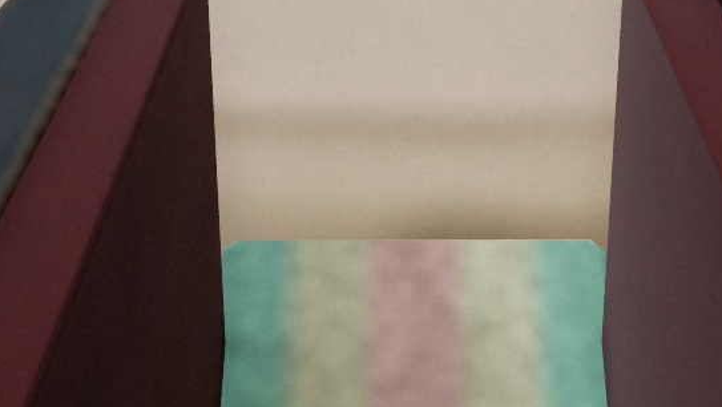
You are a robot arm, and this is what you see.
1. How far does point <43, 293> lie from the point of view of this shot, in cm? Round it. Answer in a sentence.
Seen from the camera, point <43, 293> lies at a depth of 4 cm.
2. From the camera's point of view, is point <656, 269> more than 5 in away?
no
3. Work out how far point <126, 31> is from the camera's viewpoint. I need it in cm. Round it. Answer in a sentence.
Point <126, 31> is at a depth of 6 cm.
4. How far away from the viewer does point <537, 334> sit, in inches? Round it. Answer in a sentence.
The depth of point <537, 334> is 3 in.
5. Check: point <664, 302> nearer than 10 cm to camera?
yes
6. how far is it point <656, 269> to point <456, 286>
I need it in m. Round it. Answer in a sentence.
The vector from point <656, 269> to point <456, 286> has a length of 0.02 m.
